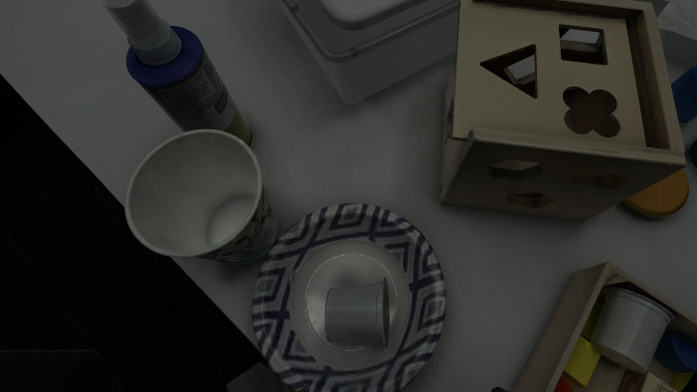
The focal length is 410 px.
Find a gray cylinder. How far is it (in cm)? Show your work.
Location: (344, 308)
Edges: (325, 313), (389, 313)
Apparent size = 389 - 325 = 64 px
True size ≈ 5.1 cm
Depth = focal length * true size / apparent size = 410 * 5.1 / 64 = 32.7 cm
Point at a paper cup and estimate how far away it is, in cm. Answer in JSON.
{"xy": [216, 178], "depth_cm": 34.4}
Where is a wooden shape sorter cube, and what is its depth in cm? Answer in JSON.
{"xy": [554, 162], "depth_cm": 28.0}
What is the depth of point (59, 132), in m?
0.408
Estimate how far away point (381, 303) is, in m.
0.303
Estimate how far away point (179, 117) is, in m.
0.319
